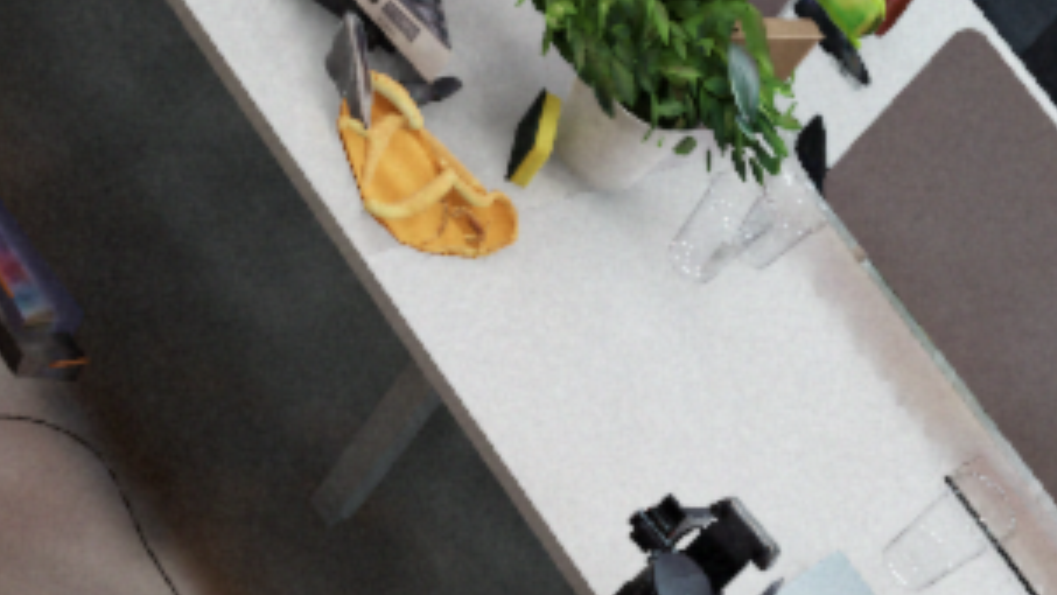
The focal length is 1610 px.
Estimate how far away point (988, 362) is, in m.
2.065
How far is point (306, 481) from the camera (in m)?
2.402
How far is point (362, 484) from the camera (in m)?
2.304
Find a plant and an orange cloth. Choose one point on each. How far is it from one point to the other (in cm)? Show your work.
Plant: pixel (649, 82), depth ≈ 174.8 cm
Orange cloth: pixel (474, 225), depth ≈ 176.3 cm
Offset across the image ≈ 24.6 cm
Depth offset = 176.3 - 174.8 = 1.5 cm
Total distance = sqrt(offset across the image^2 + depth offset^2) = sqrt(24.6^2 + 1.5^2) = 24.6 cm
